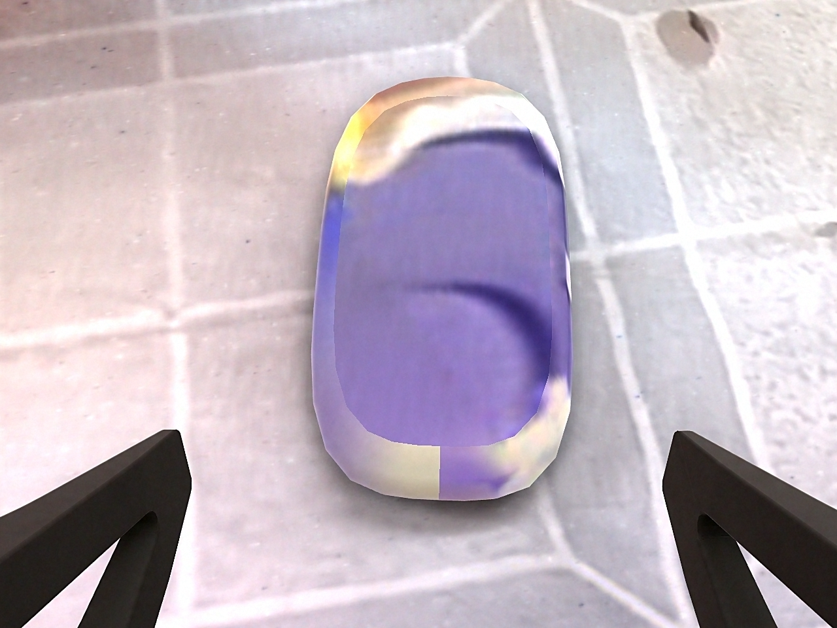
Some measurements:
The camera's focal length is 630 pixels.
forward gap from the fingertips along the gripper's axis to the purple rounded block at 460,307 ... 6.1 cm
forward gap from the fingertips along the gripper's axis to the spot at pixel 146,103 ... 14.5 cm
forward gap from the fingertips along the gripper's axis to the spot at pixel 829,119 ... 13.8 cm
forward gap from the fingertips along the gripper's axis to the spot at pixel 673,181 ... 12.0 cm
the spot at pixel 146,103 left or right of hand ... Left
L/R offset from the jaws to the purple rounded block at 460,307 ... 0.9 cm right
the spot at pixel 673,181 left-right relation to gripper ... Right
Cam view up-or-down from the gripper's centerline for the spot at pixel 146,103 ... Up
